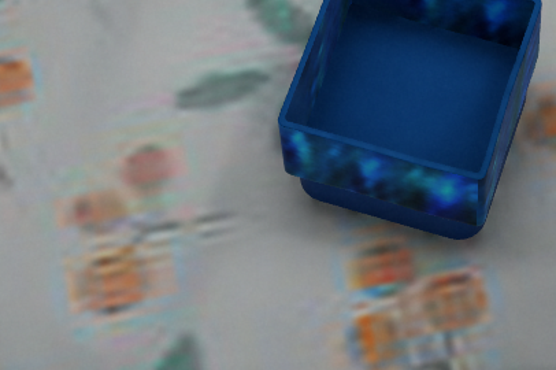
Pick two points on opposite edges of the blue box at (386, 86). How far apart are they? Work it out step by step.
Real size ≈ 6.8 cm
Opposite edges: (299, 61), (517, 124)
Size in the image = √((517 − 299)² + (124 − 61)²) = 227 px
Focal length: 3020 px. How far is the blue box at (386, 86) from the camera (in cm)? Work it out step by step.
Depth = focal length × real size / size in the image = 3020 × 6.8 / 227 = 90.5 cm
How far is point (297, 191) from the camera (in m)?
0.92
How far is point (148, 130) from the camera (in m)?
0.93
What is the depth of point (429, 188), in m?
0.87
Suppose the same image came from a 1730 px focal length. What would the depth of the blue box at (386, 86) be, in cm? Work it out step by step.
Depth = focal length × real size / size in the image = 1730 × 6.8 / 227 = 51.8 cm
